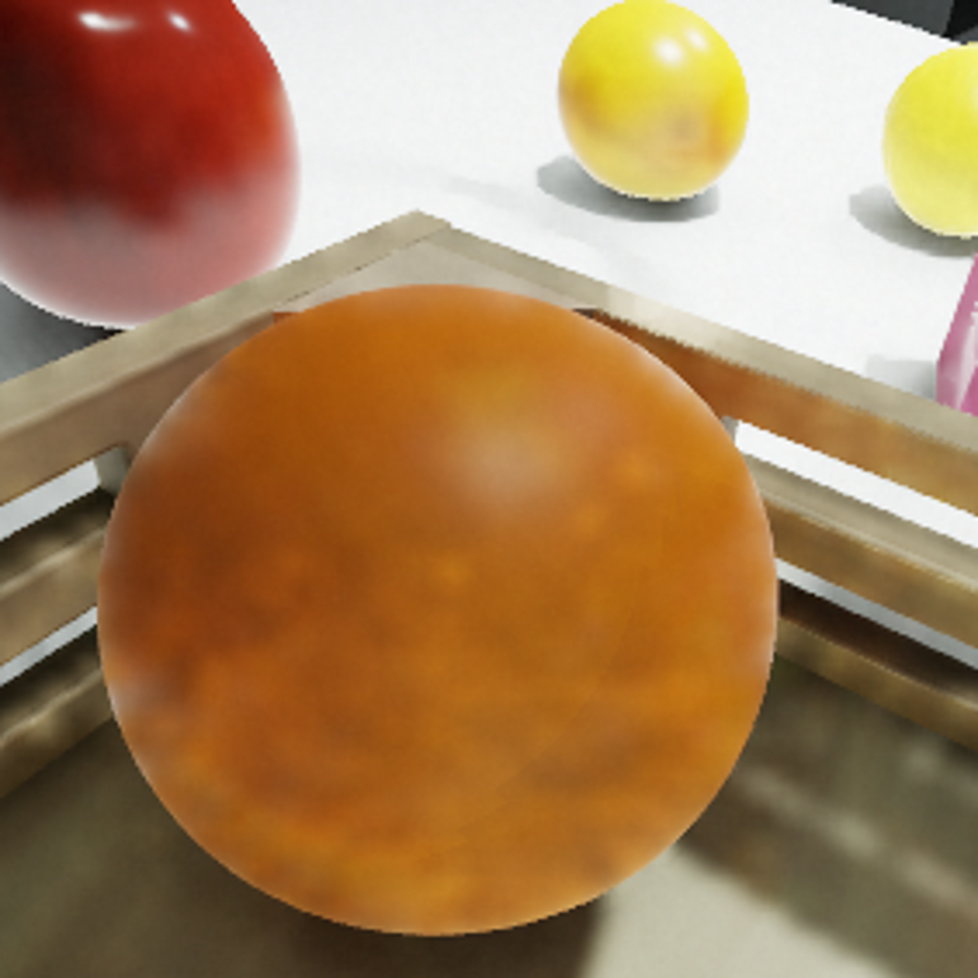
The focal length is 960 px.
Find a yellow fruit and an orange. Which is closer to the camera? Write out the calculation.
Yellow fruit: pixel (653, 119), depth ≈ 27.6 cm
Orange: pixel (358, 546), depth ≈ 7.7 cm
Comparison: 7.7 < 27.6
Answer: orange
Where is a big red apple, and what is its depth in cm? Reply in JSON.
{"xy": [133, 91], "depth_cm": 18.1}
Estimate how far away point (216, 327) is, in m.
0.12
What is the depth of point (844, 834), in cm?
12.9
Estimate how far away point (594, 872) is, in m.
0.09
